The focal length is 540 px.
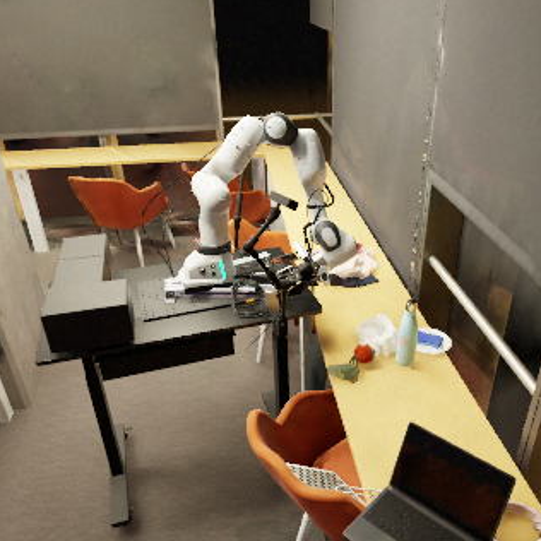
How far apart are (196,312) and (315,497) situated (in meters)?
0.87

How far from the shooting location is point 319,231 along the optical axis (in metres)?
1.93

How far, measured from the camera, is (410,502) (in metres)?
1.40

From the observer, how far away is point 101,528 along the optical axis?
88.82 inches

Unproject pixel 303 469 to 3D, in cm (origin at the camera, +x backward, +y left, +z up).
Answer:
(-173.4, -11.8, -66.8)

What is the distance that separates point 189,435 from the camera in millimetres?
2716

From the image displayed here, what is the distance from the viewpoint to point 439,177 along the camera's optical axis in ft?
6.82

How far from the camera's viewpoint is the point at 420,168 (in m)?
2.32

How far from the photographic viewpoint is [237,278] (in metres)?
2.21

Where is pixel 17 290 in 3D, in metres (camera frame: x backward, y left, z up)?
(-3.040, 1.360, -0.134)

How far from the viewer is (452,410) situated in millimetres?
1734
